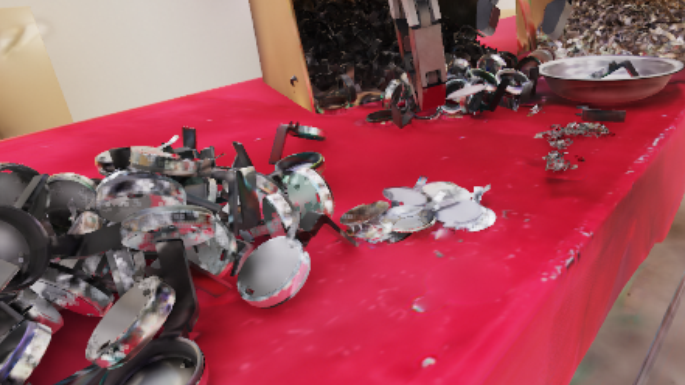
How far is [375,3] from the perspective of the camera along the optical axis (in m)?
1.436

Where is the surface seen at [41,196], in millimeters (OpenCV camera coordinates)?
(-294, 3, 516)

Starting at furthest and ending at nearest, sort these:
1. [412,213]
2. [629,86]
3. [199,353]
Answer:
[629,86]
[412,213]
[199,353]

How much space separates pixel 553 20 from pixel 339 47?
2.323 ft

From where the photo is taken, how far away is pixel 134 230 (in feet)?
1.200

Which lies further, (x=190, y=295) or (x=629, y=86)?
(x=629, y=86)

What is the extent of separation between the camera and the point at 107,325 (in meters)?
0.361

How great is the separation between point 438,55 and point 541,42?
0.929 meters

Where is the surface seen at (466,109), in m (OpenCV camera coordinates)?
(0.233, -0.153, 0.847)

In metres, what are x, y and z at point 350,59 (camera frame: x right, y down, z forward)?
(0.030, -0.339, 1.214)

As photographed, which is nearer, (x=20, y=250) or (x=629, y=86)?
(x=20, y=250)

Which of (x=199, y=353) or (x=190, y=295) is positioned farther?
(x=190, y=295)

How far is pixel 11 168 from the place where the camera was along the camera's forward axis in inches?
18.86

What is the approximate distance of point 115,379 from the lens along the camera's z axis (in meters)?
0.355

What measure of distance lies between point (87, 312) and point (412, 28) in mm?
453

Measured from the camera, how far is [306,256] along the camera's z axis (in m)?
0.427

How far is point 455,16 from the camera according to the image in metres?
1.422

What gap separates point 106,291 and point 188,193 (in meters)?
0.107

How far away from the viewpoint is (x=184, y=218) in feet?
1.215

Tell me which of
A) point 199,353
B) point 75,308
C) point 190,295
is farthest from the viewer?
point 75,308

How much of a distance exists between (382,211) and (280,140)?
0.302 meters

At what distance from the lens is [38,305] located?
0.423 meters

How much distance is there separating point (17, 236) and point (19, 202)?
0.033 meters
